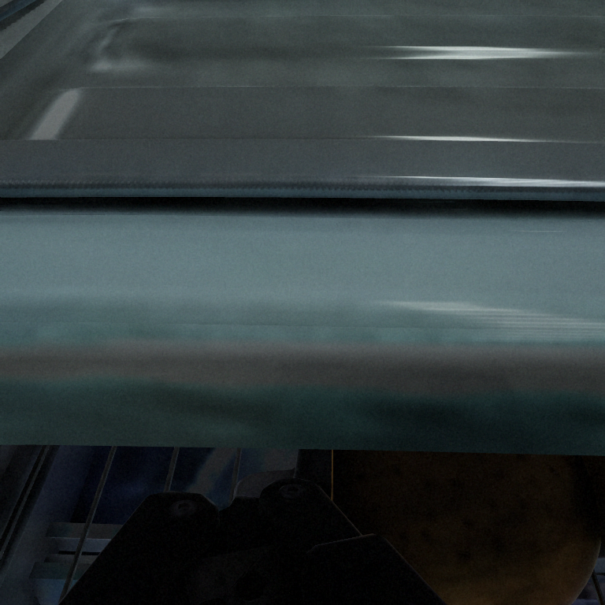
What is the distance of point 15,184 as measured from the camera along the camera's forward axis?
69 millimetres

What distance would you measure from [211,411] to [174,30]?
0.103 meters

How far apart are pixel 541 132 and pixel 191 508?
81 mm

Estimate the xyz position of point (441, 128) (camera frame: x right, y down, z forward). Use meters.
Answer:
(0.021, -0.026, 0.102)

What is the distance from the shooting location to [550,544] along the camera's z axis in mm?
139

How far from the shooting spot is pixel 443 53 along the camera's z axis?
0.128 m

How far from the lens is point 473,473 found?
14.6 cm

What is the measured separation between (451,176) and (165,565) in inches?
2.73

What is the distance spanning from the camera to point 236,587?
115mm

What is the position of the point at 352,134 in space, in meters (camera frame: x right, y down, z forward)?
(0.007, -0.025, 0.100)

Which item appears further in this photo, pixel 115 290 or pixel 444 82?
pixel 444 82

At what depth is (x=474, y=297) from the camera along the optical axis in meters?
0.058

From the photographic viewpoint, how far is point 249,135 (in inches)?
3.95

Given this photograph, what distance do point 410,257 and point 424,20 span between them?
9.5 centimetres

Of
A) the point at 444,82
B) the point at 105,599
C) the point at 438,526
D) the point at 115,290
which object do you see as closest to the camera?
the point at 115,290

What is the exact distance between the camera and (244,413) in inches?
2.37

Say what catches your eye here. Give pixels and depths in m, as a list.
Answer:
- oven wire rack (101, 488): 0.183 m

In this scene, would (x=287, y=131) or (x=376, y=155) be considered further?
(x=287, y=131)
